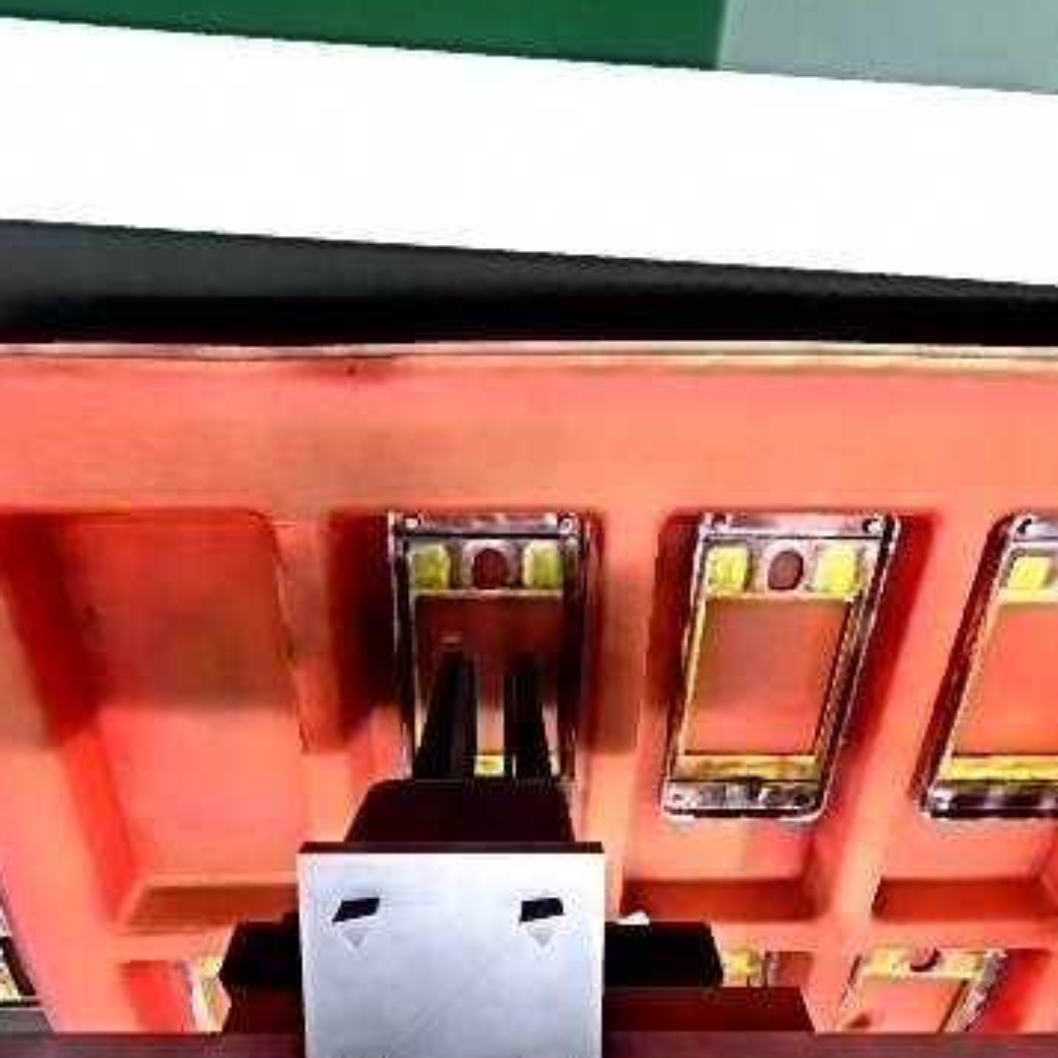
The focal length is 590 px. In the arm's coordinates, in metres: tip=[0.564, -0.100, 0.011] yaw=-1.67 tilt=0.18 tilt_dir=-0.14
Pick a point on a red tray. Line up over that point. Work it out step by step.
Red tray: pixel (182, 647)
Going straight down, the gripper lands at: (490, 668)
Offset right in the picture ≈ -0.082 m
Offset up in the picture ≈ 0.007 m
Picture right, in the arm's axes = (cos(yaw), sin(yaw)) = (cos(-1.67), sin(-1.67)) = (-0.099, -0.995)
Picture up, in the arm's axes = (-sin(yaw), cos(yaw)) = (0.995, -0.099)
Move = offset right × picture right + offset up × picture up = -0.082 × (-0.099, -0.995) + 0.007 × (0.995, -0.099) = (0.015, 0.081) m
Goal = tip + move = (0.564, -0.100) + (0.015, 0.081) = (0.579, -0.019) m
Length of the move = √(0.015² + 0.081²) = 0.082 m
Lined up already (within 0.02 m)? 0.082 ≥ 0.02, so no
